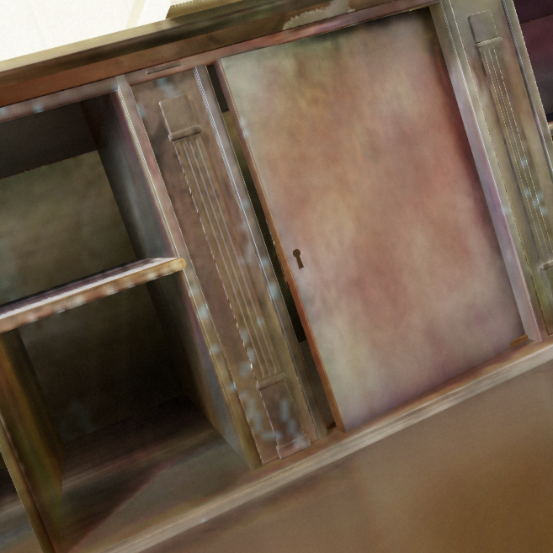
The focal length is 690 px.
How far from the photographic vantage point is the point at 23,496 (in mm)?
354

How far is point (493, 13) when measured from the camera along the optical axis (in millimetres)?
429

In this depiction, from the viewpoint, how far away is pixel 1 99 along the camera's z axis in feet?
1.125

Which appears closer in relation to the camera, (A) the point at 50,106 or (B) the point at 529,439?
(B) the point at 529,439

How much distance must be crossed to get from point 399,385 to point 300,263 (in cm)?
9.8

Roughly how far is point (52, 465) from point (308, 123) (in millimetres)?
287

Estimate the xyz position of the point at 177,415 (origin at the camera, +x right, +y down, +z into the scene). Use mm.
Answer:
(-80, 113, 559)

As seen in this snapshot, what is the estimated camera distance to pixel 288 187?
38.8cm

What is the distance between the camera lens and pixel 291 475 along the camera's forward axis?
0.375 meters

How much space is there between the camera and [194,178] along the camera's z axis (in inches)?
14.84

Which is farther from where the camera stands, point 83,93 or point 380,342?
point 380,342

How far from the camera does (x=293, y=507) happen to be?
341mm

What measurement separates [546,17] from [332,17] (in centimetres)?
43.2

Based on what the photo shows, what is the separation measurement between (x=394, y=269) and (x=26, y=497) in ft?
0.784

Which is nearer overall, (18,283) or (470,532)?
(470,532)

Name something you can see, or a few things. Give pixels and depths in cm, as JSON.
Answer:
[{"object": "small cabinet door", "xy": [338, 146], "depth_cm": 40.2}]

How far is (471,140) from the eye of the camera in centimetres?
43.5

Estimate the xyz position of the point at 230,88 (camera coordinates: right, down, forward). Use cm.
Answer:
(-2.5, -10.2, 37.6)
